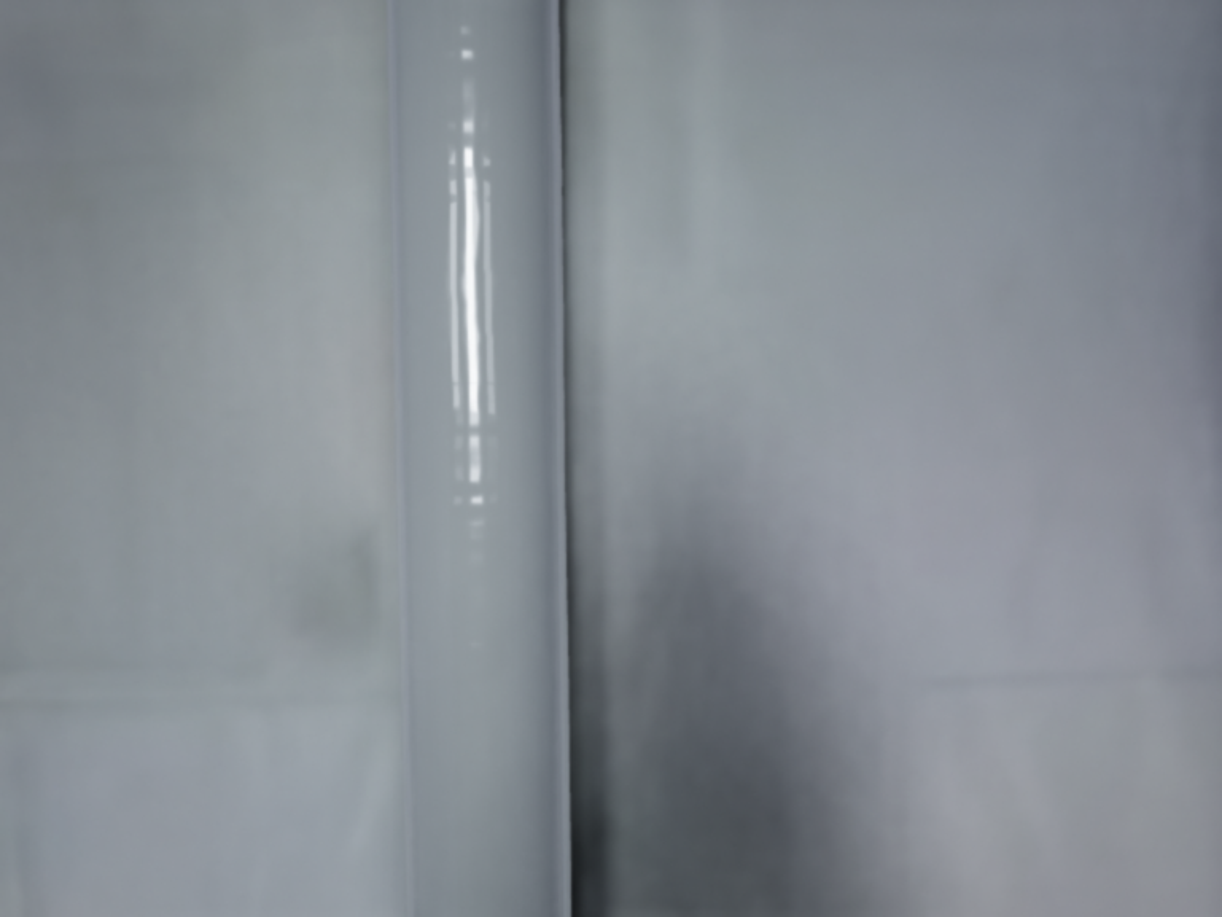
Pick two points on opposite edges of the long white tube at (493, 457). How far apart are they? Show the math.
Actual size ~ 4.7 cm
Edge pixels: (394, 459), (564, 456)
Size in the image = sqrt((564 - 394)**2 + (459 - 456)**2) = 170 px
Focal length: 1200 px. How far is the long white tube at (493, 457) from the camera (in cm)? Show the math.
Depth = focal length * actual size / size in the image = 1200 * 4.7 / 170 = 33.2 cm
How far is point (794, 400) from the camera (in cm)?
36.3
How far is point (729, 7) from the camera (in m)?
0.36
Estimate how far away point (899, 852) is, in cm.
36.9
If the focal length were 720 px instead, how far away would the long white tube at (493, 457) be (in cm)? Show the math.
Depth = focal length * actual size / size in the image = 720 * 4.7 / 170 = 19.9 cm
